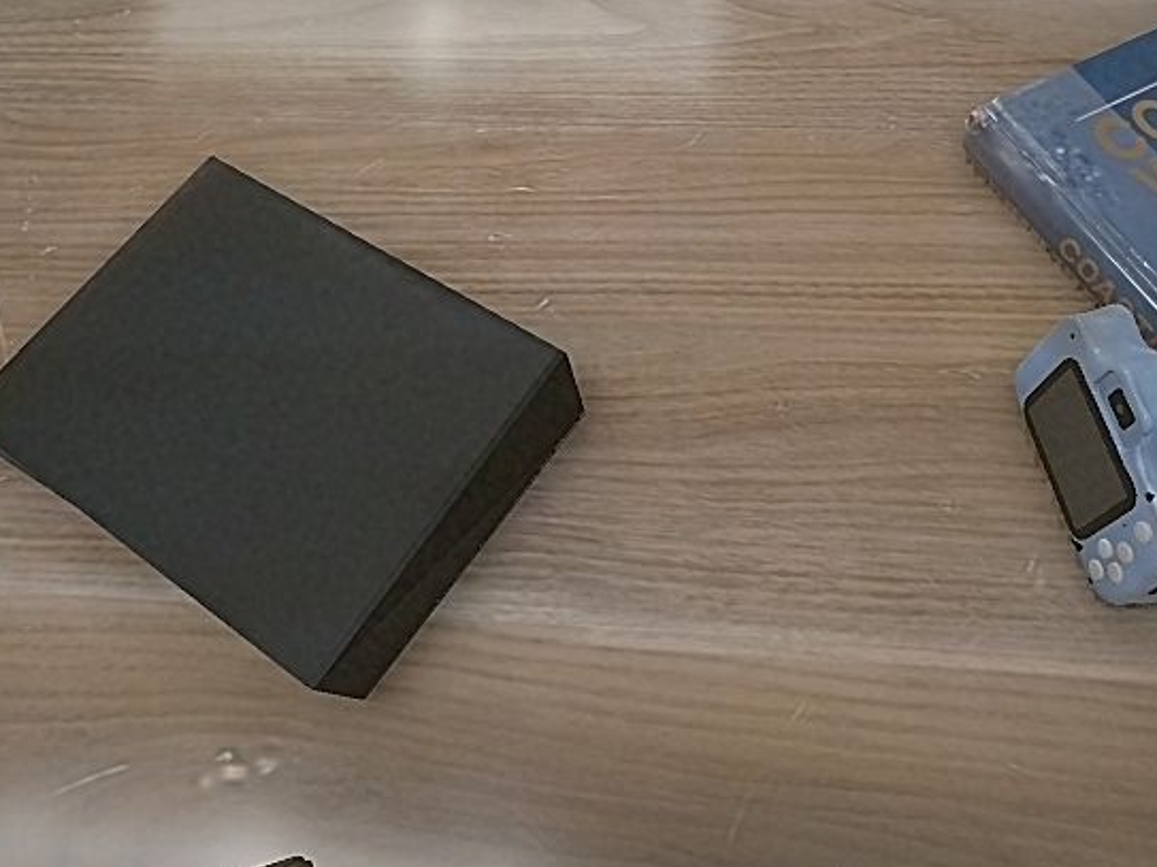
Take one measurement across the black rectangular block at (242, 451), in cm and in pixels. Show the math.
Physical span ≈ 12.5 cm
Edges: (155, 569), (389, 255)
Span in pixels = √((389 - 155)² + (569 - 255)²) = 392 px
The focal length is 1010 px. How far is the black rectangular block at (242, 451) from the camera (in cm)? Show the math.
Distance from the camera = focal length · physical span / span in pixels = 1010 · 12.5 / 392 = 32.2 cm
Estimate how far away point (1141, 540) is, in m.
0.283
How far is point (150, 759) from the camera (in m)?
0.300
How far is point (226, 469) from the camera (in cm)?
31.6
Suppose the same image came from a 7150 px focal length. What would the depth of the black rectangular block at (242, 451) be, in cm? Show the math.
Distance from the camera = focal length · physical span / span in pixels = 7150 · 12.5 / 392 = 228.0 cm
